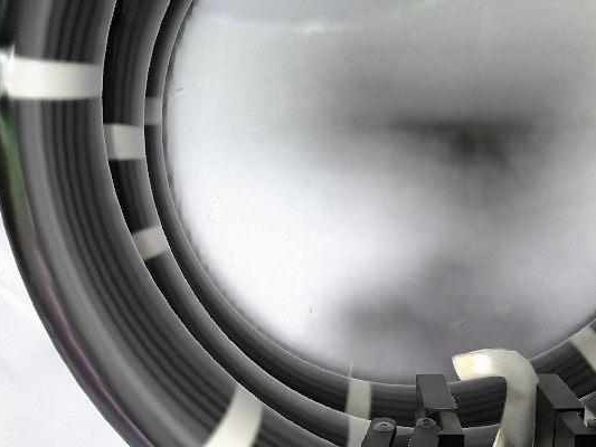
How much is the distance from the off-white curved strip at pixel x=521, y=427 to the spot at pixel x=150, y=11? roughly 19.1 cm
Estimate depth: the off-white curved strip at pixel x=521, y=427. Maybe 18.5 cm.
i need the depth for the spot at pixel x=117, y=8 About 25.4 cm.
